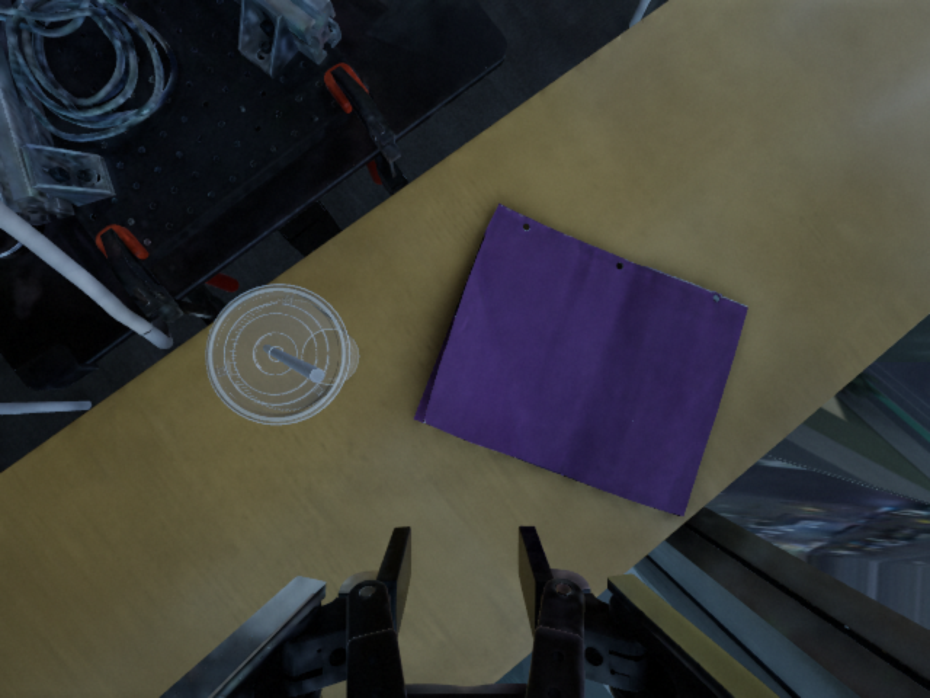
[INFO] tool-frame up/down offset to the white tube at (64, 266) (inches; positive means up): 6.0
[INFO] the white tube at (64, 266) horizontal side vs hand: left
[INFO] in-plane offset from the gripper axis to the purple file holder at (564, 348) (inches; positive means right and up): [4.1, 3.1]
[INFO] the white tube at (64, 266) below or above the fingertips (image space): above
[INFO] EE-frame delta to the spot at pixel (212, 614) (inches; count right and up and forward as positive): [-9.7, -7.1, 7.6]
